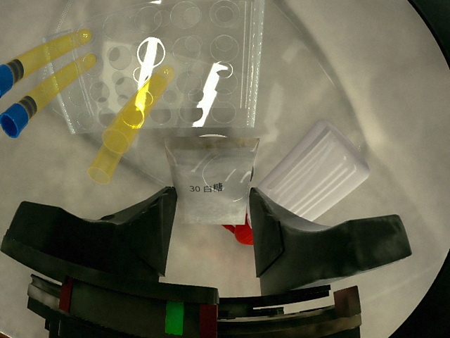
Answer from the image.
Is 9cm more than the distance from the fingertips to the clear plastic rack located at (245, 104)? yes
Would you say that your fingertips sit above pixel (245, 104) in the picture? no
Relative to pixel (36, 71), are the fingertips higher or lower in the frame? lower
